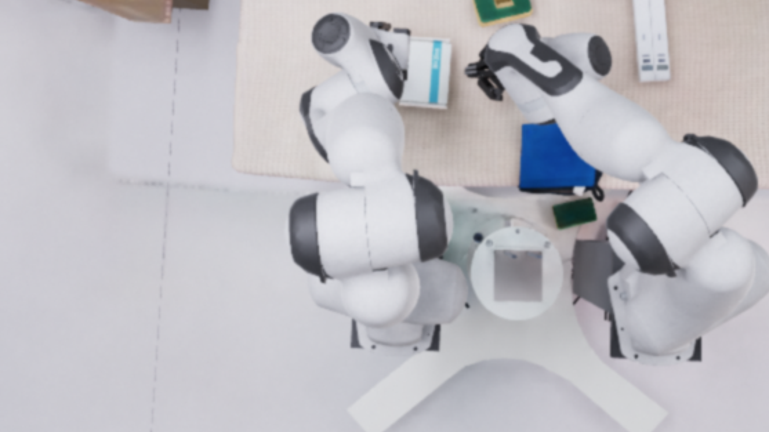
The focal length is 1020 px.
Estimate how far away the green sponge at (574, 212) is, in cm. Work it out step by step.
Physical size: about 10.4 cm
Opposite edges: (555, 218), (594, 208)
Apparent size = sqrt((594 - 555)^2 + (218 - 208)^2) = 40 px
Distance from the camera = focal length * physical size / apparent size = 1020 * 10.4 / 40 = 265.2 cm
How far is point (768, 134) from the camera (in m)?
2.02
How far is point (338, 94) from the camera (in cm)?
164.9
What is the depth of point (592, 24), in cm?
205.5
